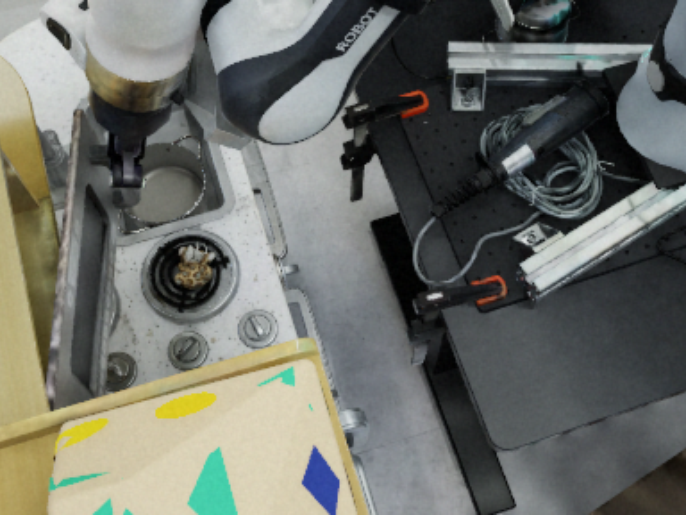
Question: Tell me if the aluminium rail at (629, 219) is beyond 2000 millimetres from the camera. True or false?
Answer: False.

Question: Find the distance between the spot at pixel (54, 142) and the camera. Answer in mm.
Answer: ~1310 millimetres.

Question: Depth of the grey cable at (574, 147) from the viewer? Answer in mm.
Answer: ~1157 millimetres.

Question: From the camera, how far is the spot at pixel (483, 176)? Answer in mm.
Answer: ~1123 millimetres.

